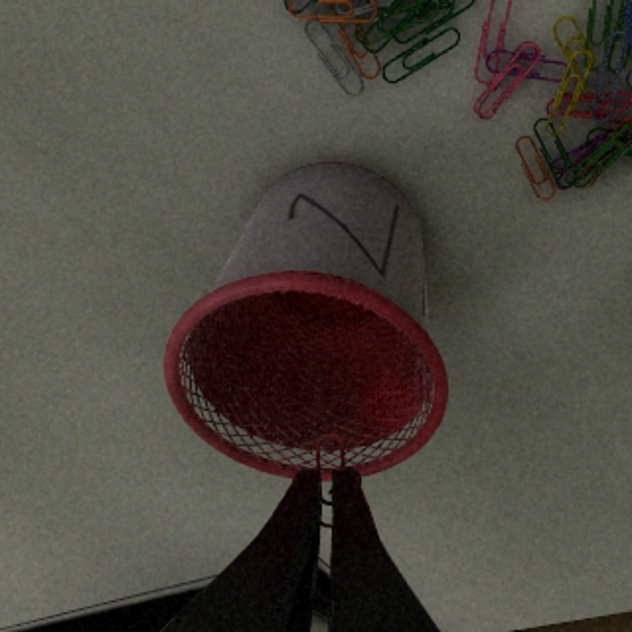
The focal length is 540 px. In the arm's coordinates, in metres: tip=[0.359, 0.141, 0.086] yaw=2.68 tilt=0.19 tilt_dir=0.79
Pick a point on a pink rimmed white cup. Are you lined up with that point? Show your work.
Pink rimmed white cup: at (348, 309)
Spot straight below the gripper: (362, 234)
Error right in the image ≈ -0.007 m
Error up in the image ≈ -0.042 m
Image right, in the arm's axes = (cos(yaw), sin(yaw)) = (cos(2.68), sin(2.68)) = (-0.895, 0.445)
Image up, in the arm's axes = (-sin(yaw), cos(yaw)) = (-0.445, -0.895)
Move = error right × image right + error up × image up = -0.007 × (-0.895, 0.445) + (-0.042) × (-0.445, -0.895) = (0.025, 0.034) m
Target = tip + move = (0.359, 0.141) + (0.025, 0.034) = (0.384, 0.175) m
Length of the move = √(0.025² + 0.034²) = 0.042 m
Lined up (within 0.02 m)? 0.042 ≥ 0.02, so no
